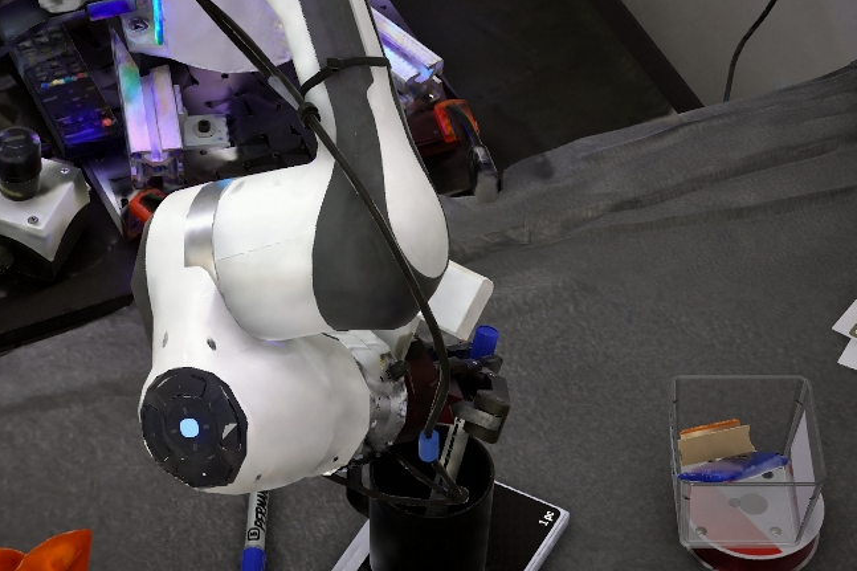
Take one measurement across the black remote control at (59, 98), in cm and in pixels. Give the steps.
Physical size ≈ 5.0 cm
Endpoints: (39, 110), (93, 80)
Size in pixels = sqrt((93 - 39)^2 + (110 - 80)^2) = 62 px
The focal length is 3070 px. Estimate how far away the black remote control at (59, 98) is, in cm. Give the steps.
Depth = focal length * physical size / size in pixels = 3070 * 5.0 / 62 = 247.6 cm
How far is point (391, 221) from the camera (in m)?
1.683
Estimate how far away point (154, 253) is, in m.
1.745
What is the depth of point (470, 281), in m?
1.814
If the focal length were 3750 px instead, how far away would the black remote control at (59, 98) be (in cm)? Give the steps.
Depth = focal length * physical size / size in pixels = 3750 * 5.0 / 62 = 302.4 cm
